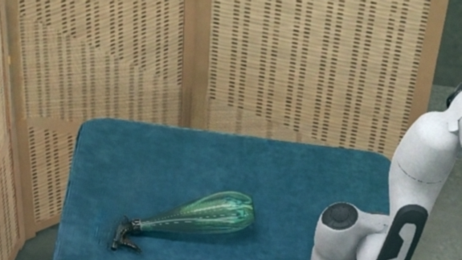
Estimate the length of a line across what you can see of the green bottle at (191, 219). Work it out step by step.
True size ≈ 30.7 cm
Opposite edges: (113, 238), (253, 205)
Size in pixels = √((253 - 113)² + (238 - 205)²) = 144 px
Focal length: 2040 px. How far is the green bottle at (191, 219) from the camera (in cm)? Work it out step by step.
Depth = focal length × true size / size in pixels = 2040 × 30.7 / 144 = 434.9 cm
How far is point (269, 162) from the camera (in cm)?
455.7
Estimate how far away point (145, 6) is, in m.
4.88
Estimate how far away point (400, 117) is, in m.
5.11
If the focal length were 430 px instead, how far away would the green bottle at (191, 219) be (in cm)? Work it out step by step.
Depth = focal length × true size / size in pixels = 430 × 30.7 / 144 = 91.7 cm
